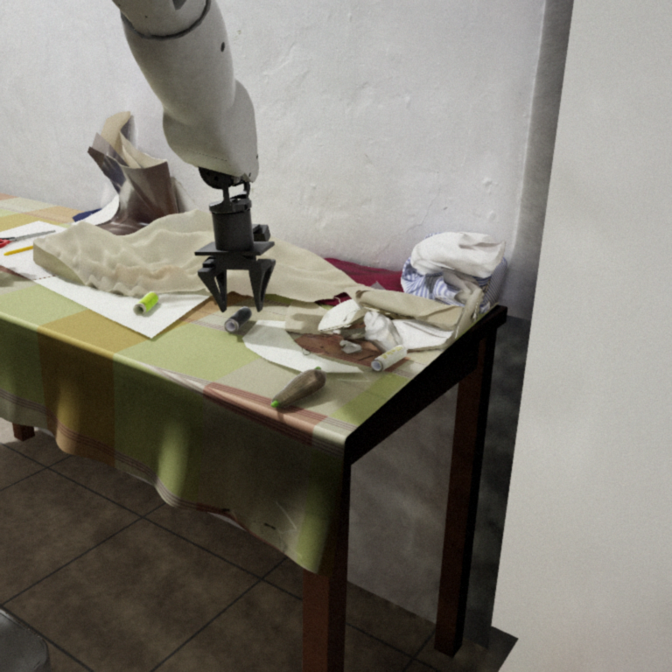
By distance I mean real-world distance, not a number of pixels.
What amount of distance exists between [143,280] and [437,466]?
66.7 cm

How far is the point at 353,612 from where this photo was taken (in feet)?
5.252

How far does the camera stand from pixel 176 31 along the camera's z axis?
2.417ft

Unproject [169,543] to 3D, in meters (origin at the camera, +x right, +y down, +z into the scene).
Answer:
(-0.409, 0.510, 1.806)

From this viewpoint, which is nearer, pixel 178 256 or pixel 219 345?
pixel 219 345

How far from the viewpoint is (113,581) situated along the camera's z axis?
5.499 feet

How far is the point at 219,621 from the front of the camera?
1.567 m

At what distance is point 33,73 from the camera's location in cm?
183.1

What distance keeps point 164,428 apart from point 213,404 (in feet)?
0.358

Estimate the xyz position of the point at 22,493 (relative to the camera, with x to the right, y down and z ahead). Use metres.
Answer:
(-0.848, 0.427, 1.988)

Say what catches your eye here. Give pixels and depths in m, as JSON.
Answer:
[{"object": "white paper", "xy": [79, 293], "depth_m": 1.259}, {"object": "crumpled cloth", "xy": [458, 262], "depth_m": 1.155}, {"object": "crumpled beige fabric scrap", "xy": [412, 303], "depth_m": 1.153}]

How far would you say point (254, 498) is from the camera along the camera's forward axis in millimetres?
932

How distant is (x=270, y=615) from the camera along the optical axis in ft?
5.209

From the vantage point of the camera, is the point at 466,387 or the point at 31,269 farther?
the point at 31,269

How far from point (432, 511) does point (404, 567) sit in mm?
174

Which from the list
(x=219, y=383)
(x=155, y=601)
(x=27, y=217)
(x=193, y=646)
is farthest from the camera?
(x=27, y=217)

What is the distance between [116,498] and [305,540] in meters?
1.241

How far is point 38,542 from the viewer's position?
1.797 metres
